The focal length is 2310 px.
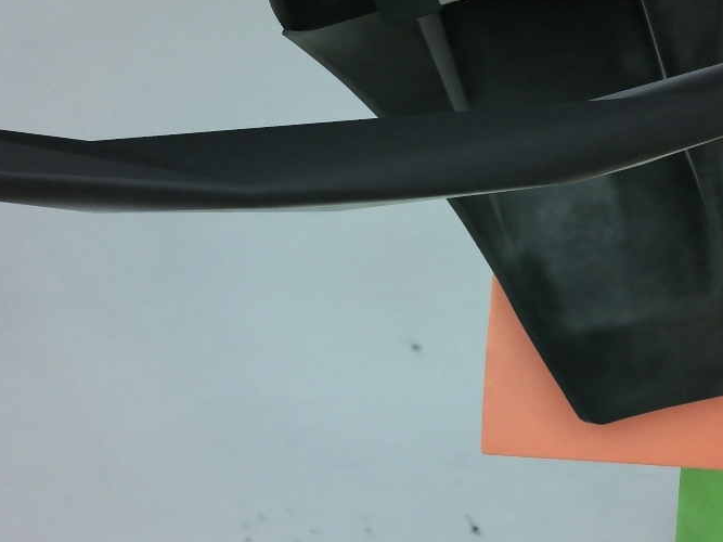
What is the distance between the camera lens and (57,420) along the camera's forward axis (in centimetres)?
47.5

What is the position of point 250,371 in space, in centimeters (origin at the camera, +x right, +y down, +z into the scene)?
(-2.4, 2.1, 49.4)

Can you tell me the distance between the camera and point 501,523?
1.428 feet

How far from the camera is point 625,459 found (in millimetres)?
294

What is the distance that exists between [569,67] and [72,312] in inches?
10.71

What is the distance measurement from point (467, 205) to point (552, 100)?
16 mm

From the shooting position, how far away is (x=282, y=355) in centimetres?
50.1

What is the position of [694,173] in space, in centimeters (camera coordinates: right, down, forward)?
(3.9, -1.1, 27.0)

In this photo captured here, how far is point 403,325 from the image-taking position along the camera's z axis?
1.687ft

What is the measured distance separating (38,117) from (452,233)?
13.9 cm

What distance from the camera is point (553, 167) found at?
133mm

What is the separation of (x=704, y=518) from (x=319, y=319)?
0.144m

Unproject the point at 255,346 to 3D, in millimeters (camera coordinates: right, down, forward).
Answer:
(-23, 16, 505)

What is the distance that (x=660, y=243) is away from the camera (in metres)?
0.275

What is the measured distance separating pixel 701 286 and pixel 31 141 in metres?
0.157

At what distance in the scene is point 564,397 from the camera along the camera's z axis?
291 millimetres

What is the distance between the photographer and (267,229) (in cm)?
56.5

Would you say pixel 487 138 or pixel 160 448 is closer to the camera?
pixel 487 138

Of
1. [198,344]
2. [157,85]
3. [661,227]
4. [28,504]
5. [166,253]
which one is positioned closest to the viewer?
[661,227]

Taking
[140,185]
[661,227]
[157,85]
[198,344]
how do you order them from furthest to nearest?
[157,85]
[198,344]
[661,227]
[140,185]

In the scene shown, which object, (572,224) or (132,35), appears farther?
(132,35)

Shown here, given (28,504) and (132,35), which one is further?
(132,35)
